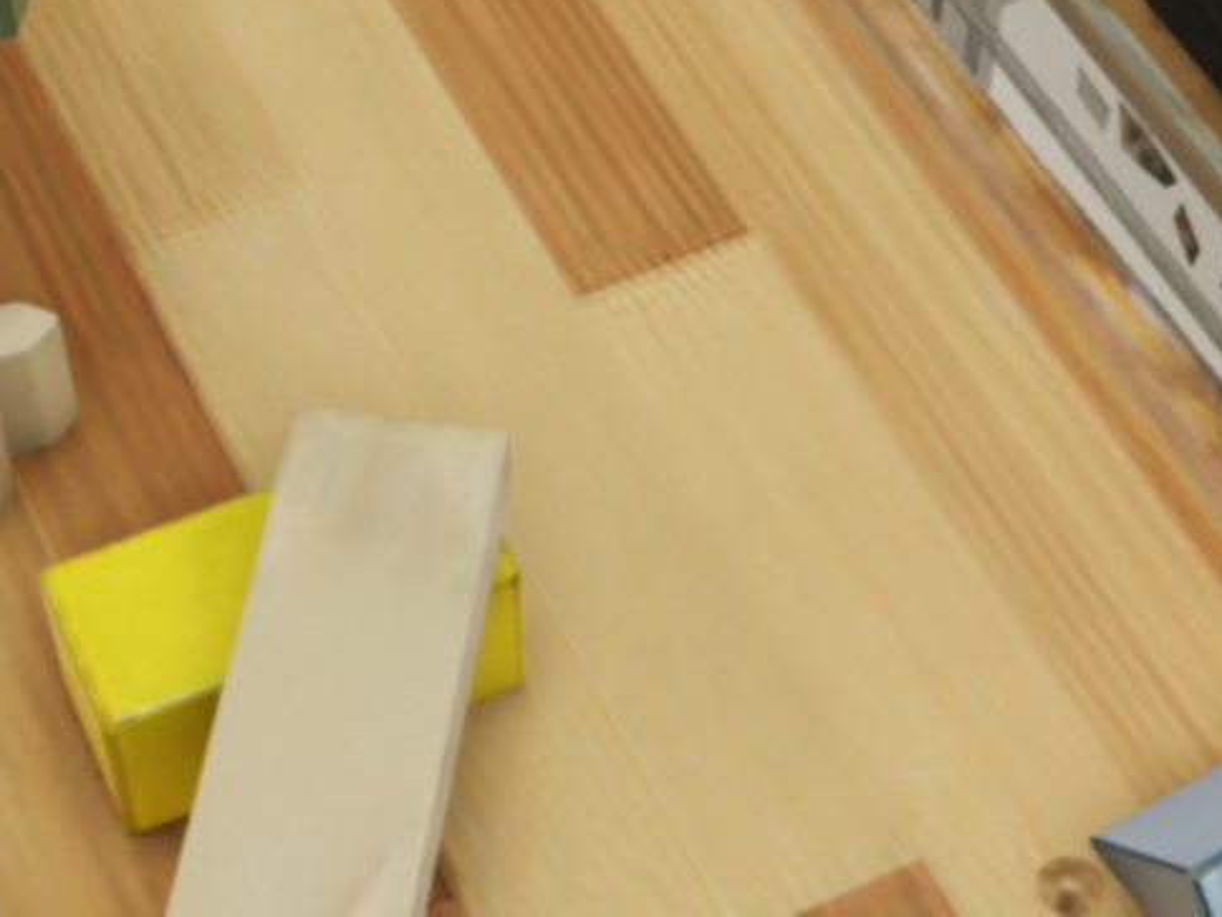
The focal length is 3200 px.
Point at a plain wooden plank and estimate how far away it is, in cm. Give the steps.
Position in the image: (347, 559)
Endpoints: (230, 652), (467, 699)
Span in the image = √((467 - 230)² + (699 - 652)²) = 242 px
Actual span ≈ 3.1 cm
Distance from the camera = focal length × actual span / span in the image = 3200 × 3.1 / 242 = 41.0 cm
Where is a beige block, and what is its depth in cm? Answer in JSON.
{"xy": [13, 362], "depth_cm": 46.6}
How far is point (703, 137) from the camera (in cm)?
51.5
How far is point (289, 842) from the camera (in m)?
0.393
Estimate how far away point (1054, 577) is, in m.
0.463
